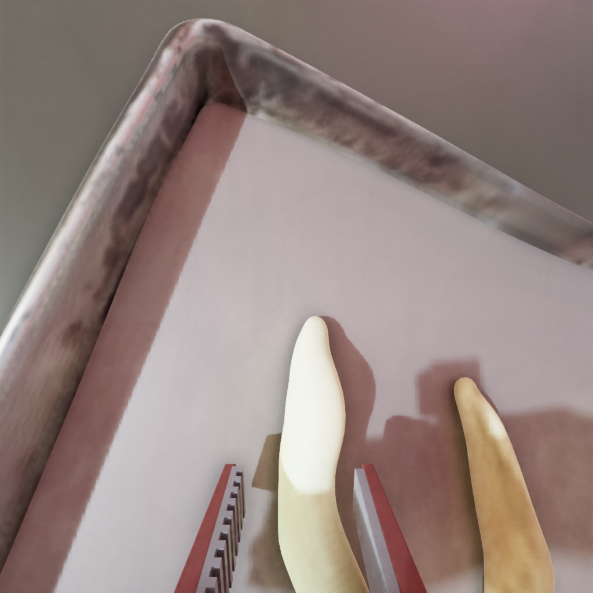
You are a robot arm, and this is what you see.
Gripper-to-point [358, 7] alignment offset, please. Use a full sentence.
For a straight-on approach to point [358, 7], shift the end effector 5.0 cm to the right and 27.8 cm up.
In the end effector's frame, what displacement reaches point [352, 326]? Use a full sentence.
Seen from the gripper's frame, the fingertips reach point [352, 326] by moving 2.9 cm to the right, 4.3 cm up and 5.7 cm forward.
How far up or down in the gripper frame must the TCP shift to be aligned with point [558, 509]? Use a full sentence.
In end-effector coordinates, the vertical delta from the gripper's pointing axis to point [558, 509] is 7.0 cm down.
In order to align with the slender curved strip @ [493, 459], should the arm translate left or right? Use a full sentence.
To reach the slender curved strip @ [493, 459], the hand has to go right.
To get my fingers lined up with point [558, 509], which way and how far do I move sideways? Use a full sentence.
Laterally, point [558, 509] lies away from the gripper tips by 15.7 cm to the right.
